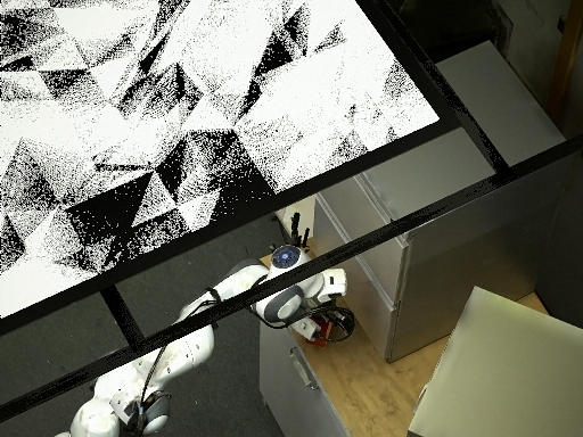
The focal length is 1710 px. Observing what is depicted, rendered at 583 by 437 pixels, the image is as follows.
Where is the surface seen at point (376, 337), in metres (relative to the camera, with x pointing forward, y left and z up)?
(4.432, -0.219, -0.308)

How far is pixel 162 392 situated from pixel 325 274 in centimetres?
49.8

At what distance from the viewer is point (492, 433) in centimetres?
356.2

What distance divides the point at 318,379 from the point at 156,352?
77.5 centimetres

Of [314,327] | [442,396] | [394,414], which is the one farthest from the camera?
[394,414]

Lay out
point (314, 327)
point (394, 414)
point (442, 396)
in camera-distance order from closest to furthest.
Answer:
1. point (442, 396)
2. point (314, 327)
3. point (394, 414)

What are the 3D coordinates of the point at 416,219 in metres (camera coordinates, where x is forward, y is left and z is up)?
(2.523, -0.183, -0.001)

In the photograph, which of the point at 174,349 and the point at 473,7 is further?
the point at 473,7

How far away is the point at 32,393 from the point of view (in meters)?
2.363

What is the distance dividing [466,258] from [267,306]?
566 millimetres

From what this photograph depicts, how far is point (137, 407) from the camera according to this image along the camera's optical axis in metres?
3.811

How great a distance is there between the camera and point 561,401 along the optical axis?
11.826 ft

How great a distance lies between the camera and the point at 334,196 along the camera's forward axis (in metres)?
4.269

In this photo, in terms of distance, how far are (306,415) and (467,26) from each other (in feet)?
3.909

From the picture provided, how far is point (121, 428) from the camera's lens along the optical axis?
457.1 centimetres

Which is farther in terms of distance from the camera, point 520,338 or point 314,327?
point 314,327

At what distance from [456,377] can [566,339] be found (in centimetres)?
26.0

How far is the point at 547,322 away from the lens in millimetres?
3702

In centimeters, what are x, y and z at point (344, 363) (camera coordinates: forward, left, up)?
(450.2, -13.9, -38.1)

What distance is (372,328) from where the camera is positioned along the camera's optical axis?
174.24 inches

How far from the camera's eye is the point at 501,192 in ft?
13.166

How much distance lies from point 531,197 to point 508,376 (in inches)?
24.96

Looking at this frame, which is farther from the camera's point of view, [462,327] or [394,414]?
[394,414]
